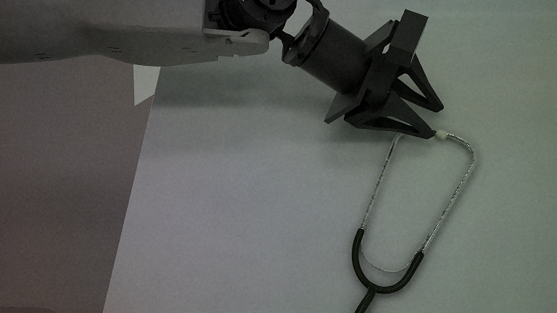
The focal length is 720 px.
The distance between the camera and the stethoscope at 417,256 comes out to 0.694 m.
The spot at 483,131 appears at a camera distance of 0.761 m.
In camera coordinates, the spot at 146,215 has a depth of 0.775 m.
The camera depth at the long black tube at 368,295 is 0.677 m.
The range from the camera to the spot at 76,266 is 1.594 m.
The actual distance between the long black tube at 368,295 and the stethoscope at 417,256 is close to 0.061 m.
